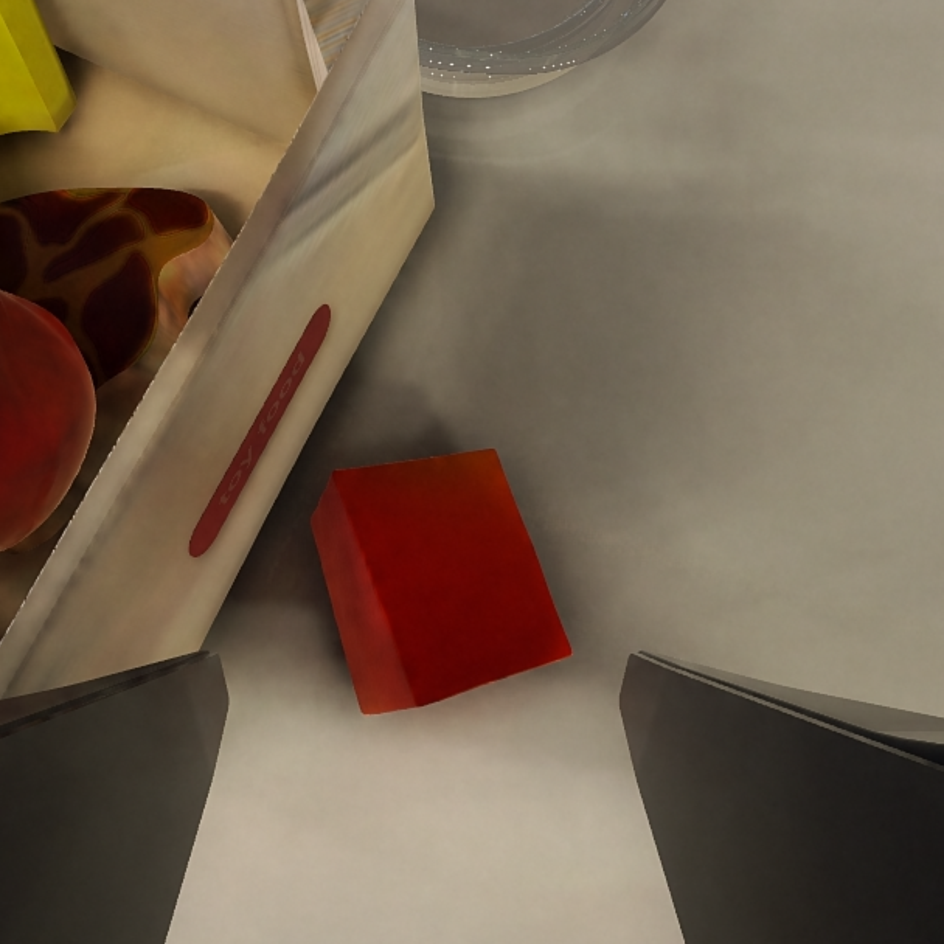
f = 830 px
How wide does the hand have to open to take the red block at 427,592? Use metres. around 0.040 metres
